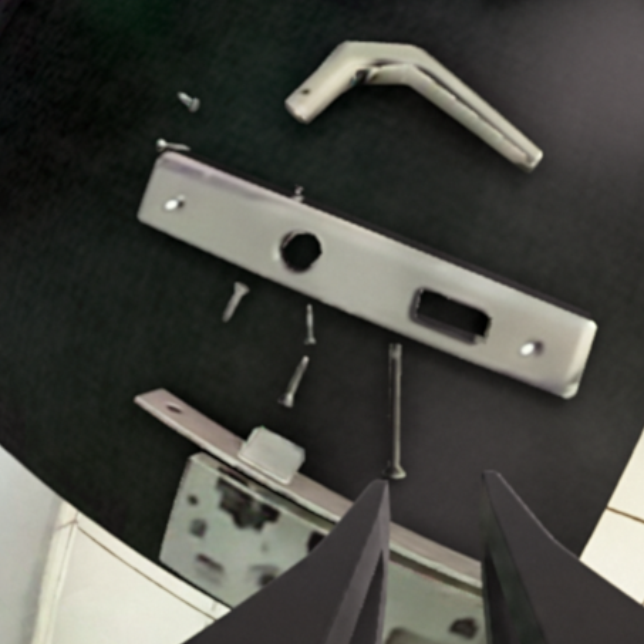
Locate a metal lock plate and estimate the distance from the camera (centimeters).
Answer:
(529, 323), 18.0 centimeters

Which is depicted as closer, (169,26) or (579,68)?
(579,68)

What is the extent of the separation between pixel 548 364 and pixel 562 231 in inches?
2.04

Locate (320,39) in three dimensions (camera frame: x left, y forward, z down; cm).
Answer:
(0.5, 21.0, -12.0)

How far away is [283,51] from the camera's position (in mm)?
214

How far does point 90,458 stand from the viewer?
0.22m

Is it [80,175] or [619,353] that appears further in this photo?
[80,175]

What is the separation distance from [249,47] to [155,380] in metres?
0.15

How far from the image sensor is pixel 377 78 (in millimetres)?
196

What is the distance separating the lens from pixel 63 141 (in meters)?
0.23

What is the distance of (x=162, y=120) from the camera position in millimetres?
223

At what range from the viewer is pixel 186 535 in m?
0.19

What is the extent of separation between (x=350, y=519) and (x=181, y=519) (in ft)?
0.42

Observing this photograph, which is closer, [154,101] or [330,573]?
[330,573]

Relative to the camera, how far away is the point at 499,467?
0.613ft

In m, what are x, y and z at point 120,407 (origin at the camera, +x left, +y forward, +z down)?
(0.087, 0.220, 0.036)

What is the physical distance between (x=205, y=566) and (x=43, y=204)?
0.574 ft

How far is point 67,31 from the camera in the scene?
0.24 meters
